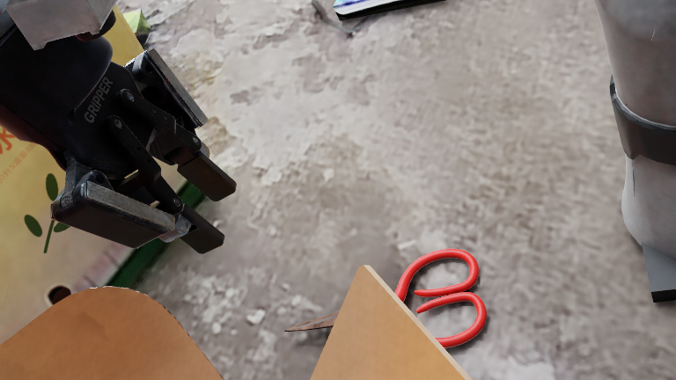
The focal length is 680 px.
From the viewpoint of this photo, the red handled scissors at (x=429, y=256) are 0.648 m away.
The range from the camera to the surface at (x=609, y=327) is 0.537 m.
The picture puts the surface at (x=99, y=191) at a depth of 0.356 m.
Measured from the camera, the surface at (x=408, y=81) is 0.861 m away.
